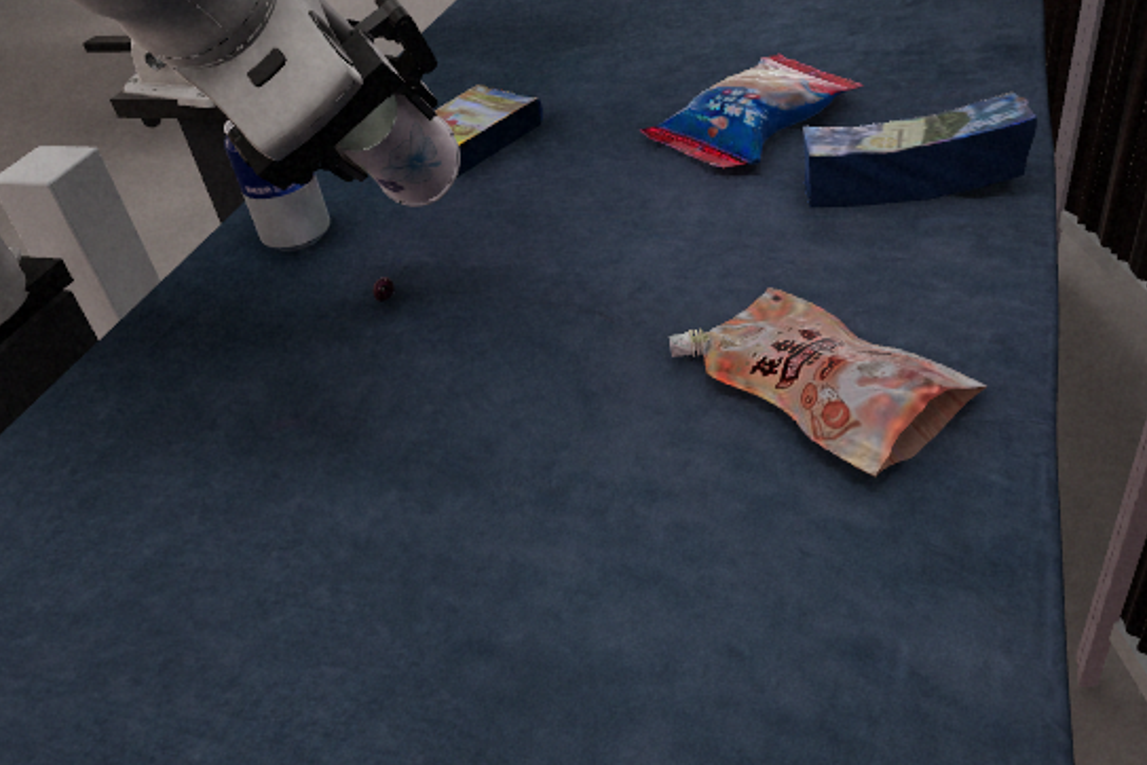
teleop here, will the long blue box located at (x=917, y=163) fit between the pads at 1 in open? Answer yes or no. No.
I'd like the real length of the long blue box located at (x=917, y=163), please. ~7.0 in.
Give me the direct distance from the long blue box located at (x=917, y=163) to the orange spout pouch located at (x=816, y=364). ~10.3 in.
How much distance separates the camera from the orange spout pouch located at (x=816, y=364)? ~25.6 in.
